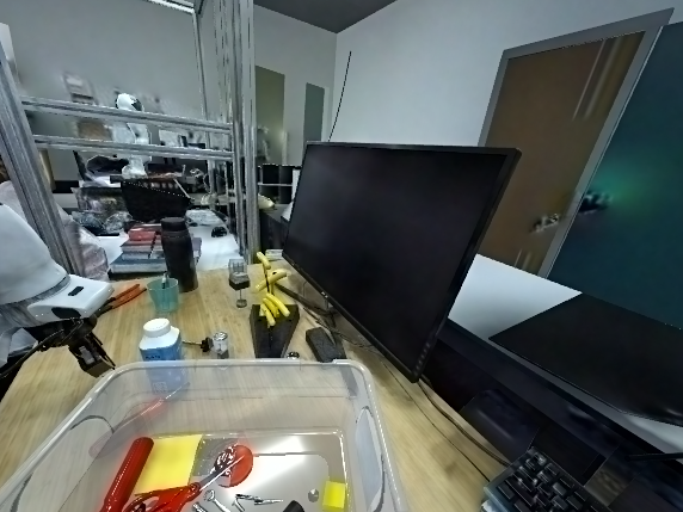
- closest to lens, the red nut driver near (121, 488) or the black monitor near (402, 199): The red nut driver.
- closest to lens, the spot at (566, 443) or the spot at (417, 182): The spot at (417, 182).
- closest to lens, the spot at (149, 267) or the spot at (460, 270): The spot at (460, 270).
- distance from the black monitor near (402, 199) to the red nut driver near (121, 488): 64.6 centimetres.
